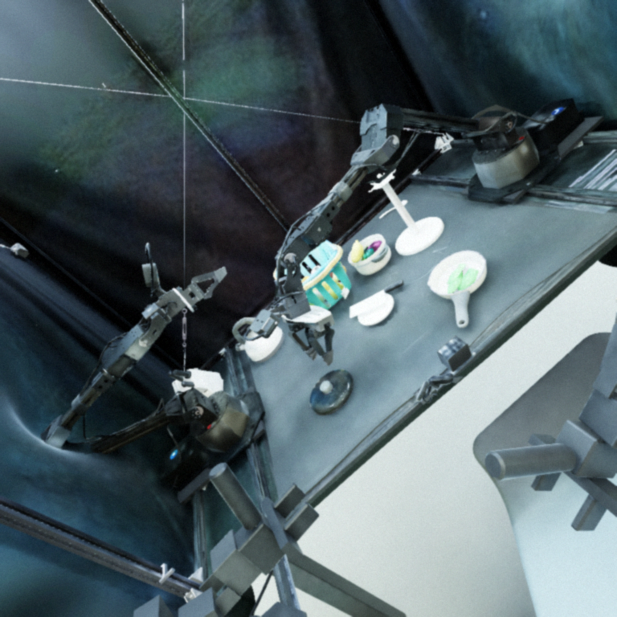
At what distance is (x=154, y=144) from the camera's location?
108.7 cm

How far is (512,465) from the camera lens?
0.33m

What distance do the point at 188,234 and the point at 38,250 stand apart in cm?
40.3

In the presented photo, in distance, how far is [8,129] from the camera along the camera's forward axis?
3.223 feet

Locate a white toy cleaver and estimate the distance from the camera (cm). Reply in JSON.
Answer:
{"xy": [361, 306], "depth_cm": 97.7}

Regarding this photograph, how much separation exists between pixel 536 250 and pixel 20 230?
1280mm

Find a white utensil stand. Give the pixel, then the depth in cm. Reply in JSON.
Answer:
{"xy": [407, 242], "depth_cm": 104.8}

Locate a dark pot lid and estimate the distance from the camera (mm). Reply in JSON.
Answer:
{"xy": [321, 394], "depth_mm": 844}

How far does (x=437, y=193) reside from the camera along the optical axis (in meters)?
1.16

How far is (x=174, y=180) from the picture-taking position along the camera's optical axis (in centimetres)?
113.4

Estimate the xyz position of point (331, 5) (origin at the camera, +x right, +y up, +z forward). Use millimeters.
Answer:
(65, 860, 1096)

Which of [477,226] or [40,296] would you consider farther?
[40,296]

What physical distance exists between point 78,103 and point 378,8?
871 millimetres

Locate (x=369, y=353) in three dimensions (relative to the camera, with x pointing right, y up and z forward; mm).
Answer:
(137, -99, 860)

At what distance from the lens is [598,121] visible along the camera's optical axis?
0.86 meters

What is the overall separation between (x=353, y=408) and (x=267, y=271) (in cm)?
66.8

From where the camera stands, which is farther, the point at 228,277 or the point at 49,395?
the point at 228,277

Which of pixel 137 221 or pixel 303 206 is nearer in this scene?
pixel 137 221

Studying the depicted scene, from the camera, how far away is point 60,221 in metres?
1.09

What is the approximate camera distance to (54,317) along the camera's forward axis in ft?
3.17

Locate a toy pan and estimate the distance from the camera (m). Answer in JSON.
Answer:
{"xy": [435, 282], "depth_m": 0.846}
